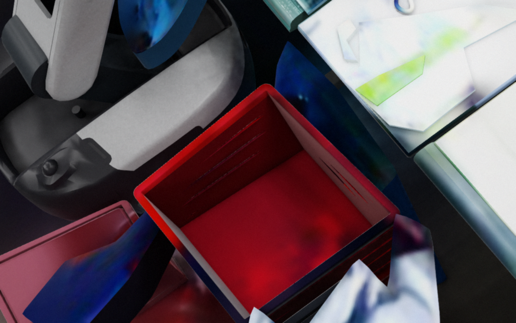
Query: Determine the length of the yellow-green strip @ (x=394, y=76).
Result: Roughly 0.13 metres
